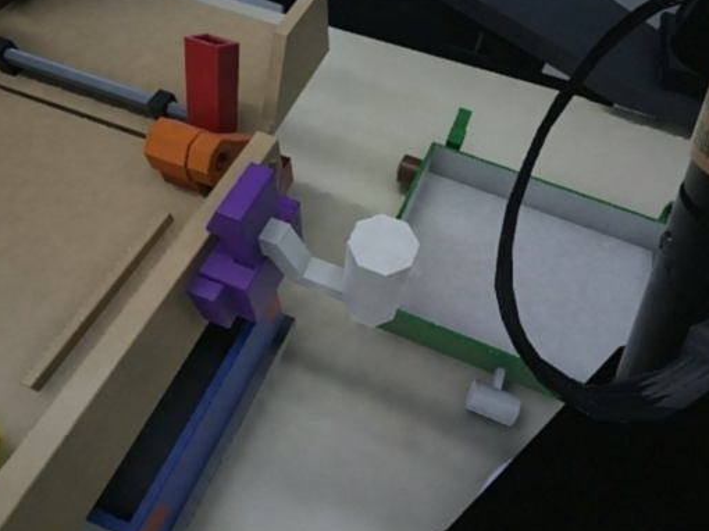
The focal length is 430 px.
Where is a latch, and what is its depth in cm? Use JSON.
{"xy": [255, 245], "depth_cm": 10.5}
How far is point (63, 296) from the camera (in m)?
0.122
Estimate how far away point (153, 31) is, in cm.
18.0
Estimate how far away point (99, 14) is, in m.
0.182
